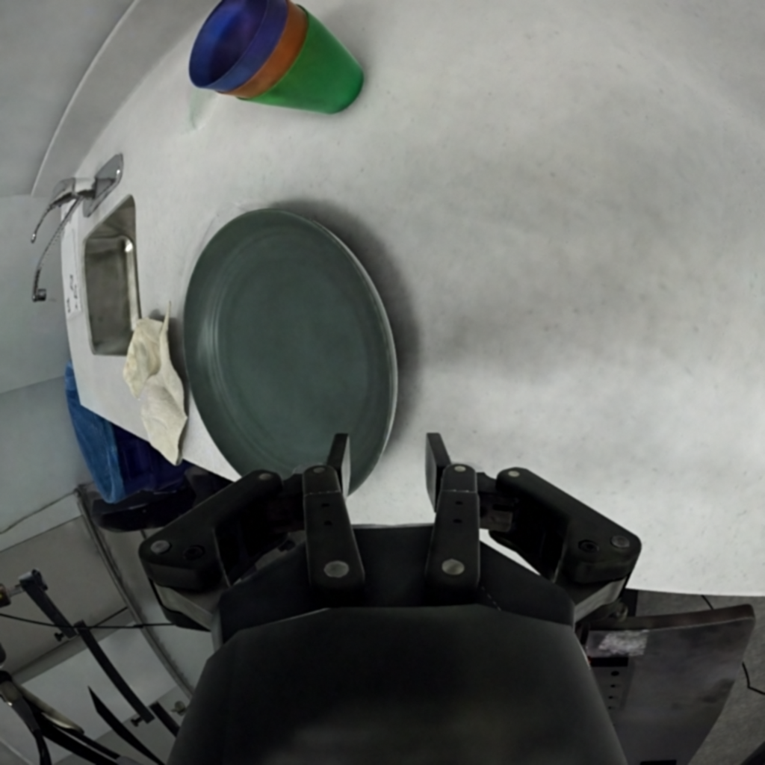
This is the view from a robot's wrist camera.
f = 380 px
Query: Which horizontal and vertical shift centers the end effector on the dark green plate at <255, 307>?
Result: Left: 4.6 inches and up: 2.5 inches
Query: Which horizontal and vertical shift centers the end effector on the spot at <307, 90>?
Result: Left: 2.0 inches and up: 8.3 inches
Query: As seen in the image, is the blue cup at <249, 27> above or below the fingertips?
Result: Above
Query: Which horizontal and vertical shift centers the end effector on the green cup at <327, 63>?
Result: Left: 1.5 inches and up: 9.0 inches
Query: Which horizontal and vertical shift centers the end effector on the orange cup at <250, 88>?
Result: Left: 3.2 inches and up: 8.0 inches
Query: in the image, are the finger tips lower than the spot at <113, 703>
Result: No
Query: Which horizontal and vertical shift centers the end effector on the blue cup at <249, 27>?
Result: Left: 3.7 inches and up: 10.7 inches
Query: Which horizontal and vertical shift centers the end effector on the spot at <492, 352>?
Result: Right: 2.6 inches and up: 1.5 inches
